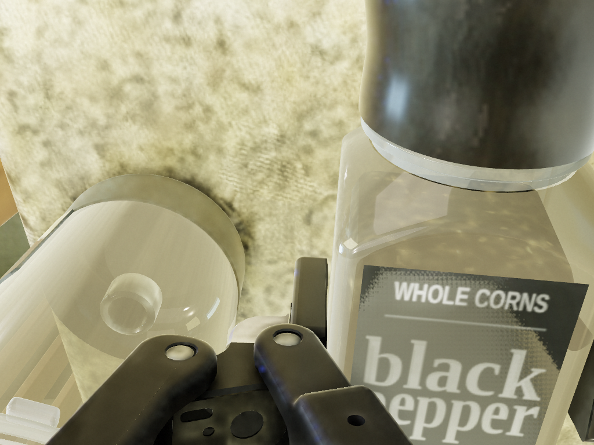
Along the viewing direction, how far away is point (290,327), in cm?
12.3 cm
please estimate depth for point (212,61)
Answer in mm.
232 mm
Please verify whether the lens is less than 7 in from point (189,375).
Yes
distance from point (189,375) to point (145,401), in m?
0.009 m
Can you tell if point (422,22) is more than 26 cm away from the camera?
No
